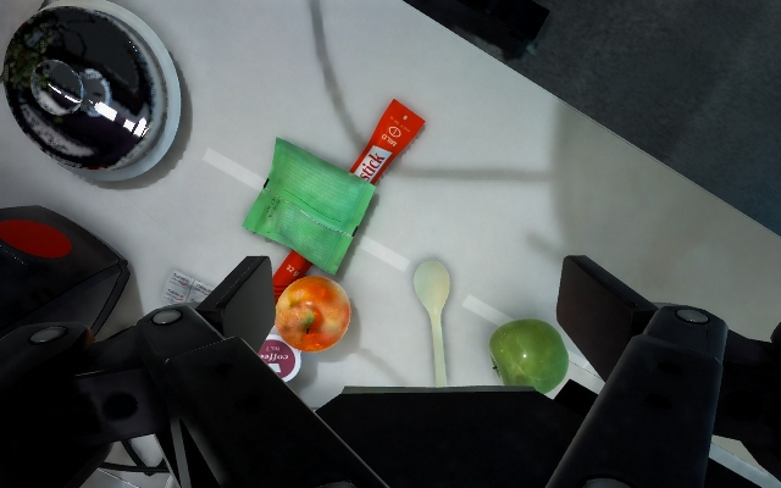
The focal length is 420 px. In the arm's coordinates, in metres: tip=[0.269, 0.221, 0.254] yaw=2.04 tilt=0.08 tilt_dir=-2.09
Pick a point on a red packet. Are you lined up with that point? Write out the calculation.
Red packet: pixel (402, 127)
Spot straight below the gripper: (410, 185)
Error right in the picture ~ -0.009 m
Error up in the picture ~ 0.051 m
Picture right, in the arm's axes = (cos(yaw), sin(yaw)) = (cos(2.04), sin(2.04)) = (-0.452, 0.892)
Picture up, in the arm's axes = (-sin(yaw), cos(yaw)) = (-0.892, -0.452)
Move = error right * picture right + error up * picture up = -0.009 * (-0.452, 0.892) + 0.051 * (-0.892, -0.452) = (-0.041, -0.031) m
Goal = tip + move = (0.269, 0.221) + (-0.041, -0.031) = (0.228, 0.190) m
Distance to move = sqrt((-0.041)**2 + (-0.031)**2) = 0.051 m
Lined up (within 0.02 m)? 0.051 >= 0.02, so no
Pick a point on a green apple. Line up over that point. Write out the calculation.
Green apple: pixel (537, 362)
Spot straight below the gripper: (410, 185)
Error right in the picture ~ 0.107 m
Error up in the picture ~ -0.140 m
Picture right, in the arm's axes = (cos(yaw), sin(yaw)) = (cos(2.04), sin(2.04)) = (-0.452, 0.892)
Picture up, in the arm's axes = (-sin(yaw), cos(yaw)) = (-0.892, -0.452)
Move = error right * picture right + error up * picture up = 0.107 * (-0.452, 0.892) + (-0.140) * (-0.892, -0.452) = (0.077, 0.159) m
Goal = tip + move = (0.269, 0.221) + (0.077, 0.159) = (0.346, 0.380) m
Distance to move = sqrt(0.077**2 + 0.159**2) = 0.177 m
Lined up to begin with (within 0.02 m)? 0.177 >= 0.02, so no
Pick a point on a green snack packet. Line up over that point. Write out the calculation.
Green snack packet: pixel (328, 199)
Spot straight below the gripper: (410, 185)
Error right in the picture ~ -0.073 m
Error up in the picture ~ -0.010 m
Picture right, in the arm's axes = (cos(yaw), sin(yaw)) = (cos(2.04), sin(2.04)) = (-0.452, 0.892)
Picture up, in the arm's axes = (-sin(yaw), cos(yaw)) = (-0.892, -0.452)
Move = error right * picture right + error up * picture up = -0.073 * (-0.452, 0.892) + (-0.010) * (-0.892, -0.452) = (0.042, -0.061) m
Goal = tip + move = (0.269, 0.221) + (0.042, -0.061) = (0.311, 0.160) m
Distance to move = sqrt(0.042**2 + (-0.061)**2) = 0.074 m
Lined up to begin with (within 0.02 m)? 0.074 >= 0.02, so no
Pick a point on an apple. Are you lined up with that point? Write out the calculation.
Apple: pixel (309, 328)
Spot straight below the gripper: (410, 185)
Error right in the picture ~ -0.087 m
Error up in the picture ~ -0.118 m
Picture right, in the arm's axes = (cos(yaw), sin(yaw)) = (cos(2.04), sin(2.04)) = (-0.452, 0.892)
Picture up, in the arm's axes = (-sin(yaw), cos(yaw)) = (-0.892, -0.452)
Move = error right * picture right + error up * picture up = -0.087 * (-0.452, 0.892) + (-0.118) * (-0.892, -0.452) = (0.145, -0.024) m
Goal = tip + move = (0.269, 0.221) + (0.145, -0.024) = (0.414, 0.197) m
Distance to move = sqrt(0.145**2 + (-0.024)**2) = 0.147 m
Lined up (within 0.02 m)? 0.147 >= 0.02, so no
